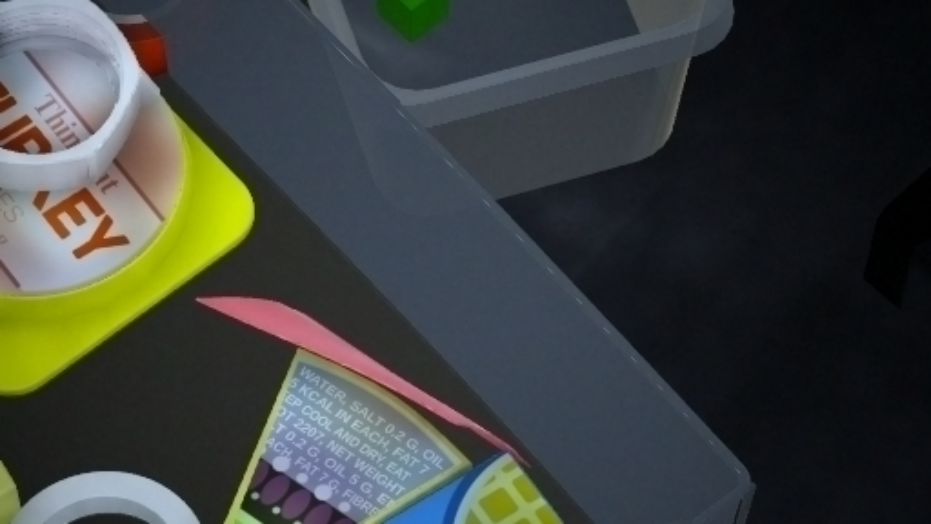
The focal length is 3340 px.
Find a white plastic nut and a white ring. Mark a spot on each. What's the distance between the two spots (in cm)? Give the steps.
White plastic nut: at (46, 28), depth ≈ 94.3 cm
White ring: at (66, 503), depth ≈ 88.0 cm
Gap across the image ≈ 13.0 cm
Depth gap = 94.3 − 88.0 = 6.3 cm
Straight-line distance = √(gap across the image² + depth gap²) = √(13.0² + 6.3²) = 14.4 cm
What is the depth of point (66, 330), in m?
0.913
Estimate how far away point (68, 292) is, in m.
0.908
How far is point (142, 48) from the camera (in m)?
0.947
